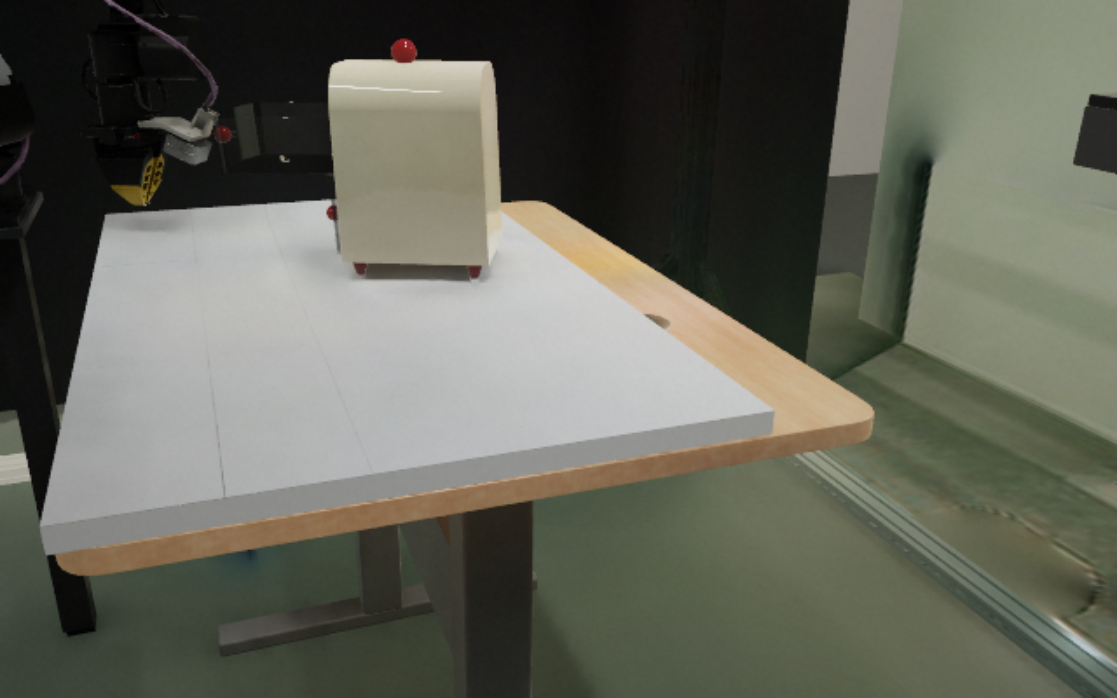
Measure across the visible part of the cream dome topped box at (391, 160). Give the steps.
Real size ≈ 28.3 cm
Edges: (221, 168), (499, 156)
Apparent size = √((499 - 221)² + (168 - 156)²) = 278 px
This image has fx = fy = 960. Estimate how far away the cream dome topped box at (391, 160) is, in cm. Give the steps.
Distance from the camera = focal length × real size / apparent size = 960 × 28.3 / 278 = 97.7 cm
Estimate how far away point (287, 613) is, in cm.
144.5
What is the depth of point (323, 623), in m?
1.428
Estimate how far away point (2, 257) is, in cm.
121.2
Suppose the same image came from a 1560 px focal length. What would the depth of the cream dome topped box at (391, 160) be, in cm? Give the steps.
Distance from the camera = focal length × real size / apparent size = 1560 × 28.3 / 278 = 158.8 cm
